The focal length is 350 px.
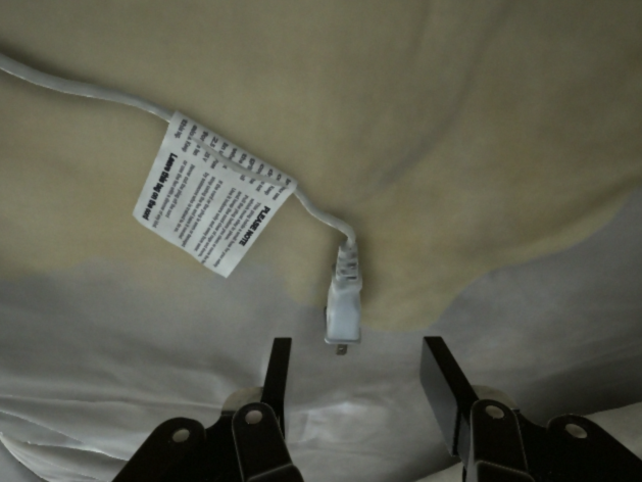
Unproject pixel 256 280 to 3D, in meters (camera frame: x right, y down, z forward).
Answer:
(-0.032, 0.020, 0.177)

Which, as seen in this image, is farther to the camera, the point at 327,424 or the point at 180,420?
the point at 327,424

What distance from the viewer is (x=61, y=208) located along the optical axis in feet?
0.477

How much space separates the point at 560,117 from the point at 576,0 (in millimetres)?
35

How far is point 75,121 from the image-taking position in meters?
0.123

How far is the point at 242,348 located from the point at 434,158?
14.8 centimetres

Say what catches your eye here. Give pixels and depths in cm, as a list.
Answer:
- white cord label (221, 199): 14.3 cm
- white plug (344, 329): 17.6 cm

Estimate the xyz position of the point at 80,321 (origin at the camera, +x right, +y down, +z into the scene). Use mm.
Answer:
(-126, 42, 184)

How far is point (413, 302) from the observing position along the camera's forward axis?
194 millimetres

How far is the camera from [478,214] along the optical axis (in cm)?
14.9

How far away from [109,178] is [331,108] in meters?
0.091

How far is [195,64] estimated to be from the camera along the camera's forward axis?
0.358 ft

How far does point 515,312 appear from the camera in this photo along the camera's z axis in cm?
19.2

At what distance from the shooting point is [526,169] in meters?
0.135

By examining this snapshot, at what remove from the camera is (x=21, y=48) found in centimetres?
10.8

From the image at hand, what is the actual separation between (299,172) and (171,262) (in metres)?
0.079

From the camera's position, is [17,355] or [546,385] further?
[546,385]

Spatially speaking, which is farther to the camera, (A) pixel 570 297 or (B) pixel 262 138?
(A) pixel 570 297
